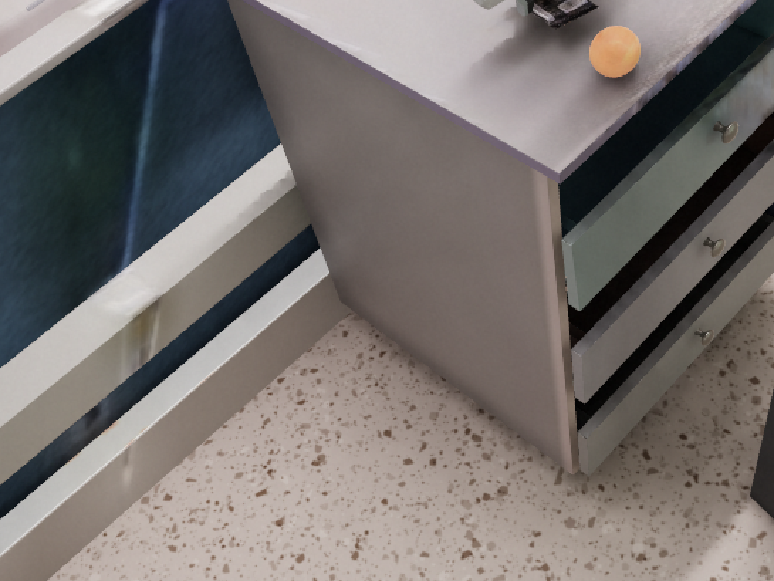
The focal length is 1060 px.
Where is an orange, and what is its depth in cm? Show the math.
Pixel: (611, 44)
Opposite edges: (589, 51), (640, 51)
Apparent size = 640 - 589 = 51 px
Actual size: about 5.7 cm
Depth = focal length * actual size / apparent size = 1060 * 5.7 / 51 = 118.5 cm
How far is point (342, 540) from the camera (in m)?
1.91
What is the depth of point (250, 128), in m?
1.84
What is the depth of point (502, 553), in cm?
185.0
